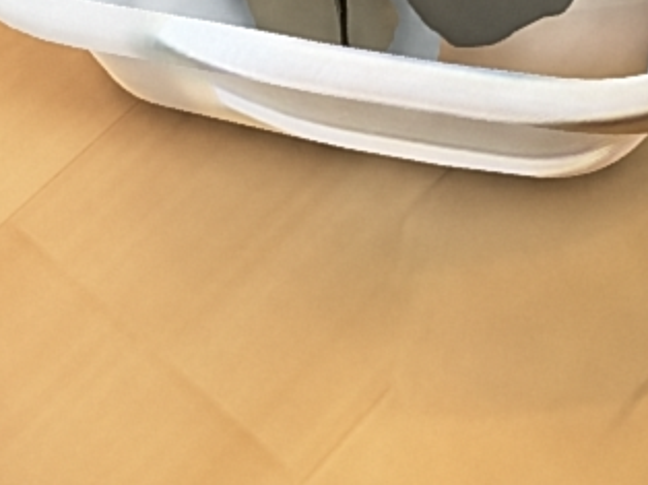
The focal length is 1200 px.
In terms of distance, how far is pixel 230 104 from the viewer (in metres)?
0.530

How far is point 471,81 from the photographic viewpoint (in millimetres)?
435

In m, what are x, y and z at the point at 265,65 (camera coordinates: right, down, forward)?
(-0.022, -0.066, 0.444)

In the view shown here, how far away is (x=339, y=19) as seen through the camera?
536 millimetres

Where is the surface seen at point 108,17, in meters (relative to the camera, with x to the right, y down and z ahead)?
(-0.083, -0.087, 0.453)

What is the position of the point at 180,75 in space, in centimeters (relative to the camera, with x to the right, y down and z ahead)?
(-6.2, -7.2, 51.2)

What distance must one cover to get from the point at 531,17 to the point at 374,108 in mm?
72

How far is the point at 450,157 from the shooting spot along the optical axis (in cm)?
52.8

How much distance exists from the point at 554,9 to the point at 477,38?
3.4cm

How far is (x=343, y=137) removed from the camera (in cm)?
53.1

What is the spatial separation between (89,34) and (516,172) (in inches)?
7.77

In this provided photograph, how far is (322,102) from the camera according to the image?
498 mm

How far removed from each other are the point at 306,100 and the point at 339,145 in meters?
0.048

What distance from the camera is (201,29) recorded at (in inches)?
17.70

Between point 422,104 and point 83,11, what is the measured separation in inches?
5.30

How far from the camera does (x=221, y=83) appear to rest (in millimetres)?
508

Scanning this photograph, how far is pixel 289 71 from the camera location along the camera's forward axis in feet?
1.455
